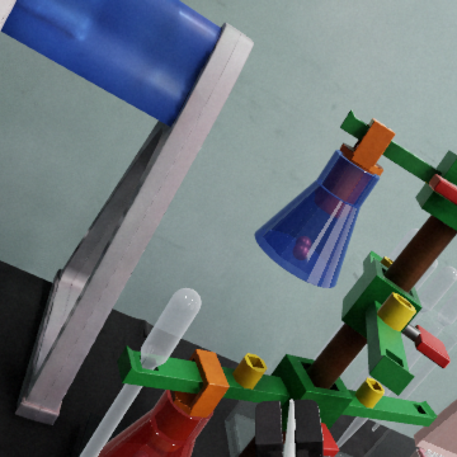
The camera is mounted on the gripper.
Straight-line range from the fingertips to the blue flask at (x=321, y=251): four inches.
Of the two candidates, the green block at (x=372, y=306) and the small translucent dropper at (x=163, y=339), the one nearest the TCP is the small translucent dropper.
